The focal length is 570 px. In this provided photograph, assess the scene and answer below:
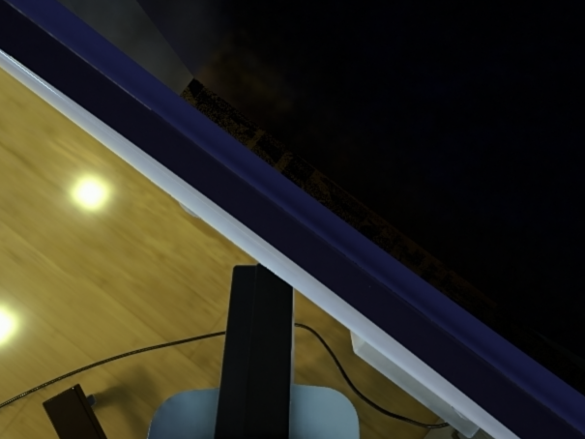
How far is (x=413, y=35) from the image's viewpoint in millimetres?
308

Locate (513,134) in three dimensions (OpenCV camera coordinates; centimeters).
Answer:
(13.3, -5.1, 33.8)

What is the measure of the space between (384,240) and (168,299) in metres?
0.509

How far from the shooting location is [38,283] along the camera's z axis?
131.0 cm

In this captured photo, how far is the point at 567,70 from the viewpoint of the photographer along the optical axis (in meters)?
0.236

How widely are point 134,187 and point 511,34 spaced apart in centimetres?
116.2

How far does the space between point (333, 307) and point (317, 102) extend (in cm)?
59.1

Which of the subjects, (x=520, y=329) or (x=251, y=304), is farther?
(x=520, y=329)

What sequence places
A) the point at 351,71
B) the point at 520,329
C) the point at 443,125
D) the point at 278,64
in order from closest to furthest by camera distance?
the point at 443,125 → the point at 351,71 → the point at 278,64 → the point at 520,329

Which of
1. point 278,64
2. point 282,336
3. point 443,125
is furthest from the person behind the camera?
point 278,64

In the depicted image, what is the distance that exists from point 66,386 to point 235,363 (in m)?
1.349

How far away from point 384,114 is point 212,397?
0.423 m

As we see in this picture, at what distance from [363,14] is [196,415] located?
0.284 m

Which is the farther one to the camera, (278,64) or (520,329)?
(520,329)

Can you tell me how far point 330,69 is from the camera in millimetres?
479

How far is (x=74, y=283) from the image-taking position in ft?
4.290

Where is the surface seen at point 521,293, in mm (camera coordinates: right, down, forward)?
(361, 116, 888)

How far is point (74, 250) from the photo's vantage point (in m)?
1.310

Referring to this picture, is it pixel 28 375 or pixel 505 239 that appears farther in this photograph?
pixel 28 375

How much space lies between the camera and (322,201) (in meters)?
1.296

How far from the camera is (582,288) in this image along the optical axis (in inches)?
22.73

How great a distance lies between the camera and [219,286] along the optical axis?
4.259 ft

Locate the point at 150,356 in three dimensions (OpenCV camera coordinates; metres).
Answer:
(-0.322, 0.310, 1.299)
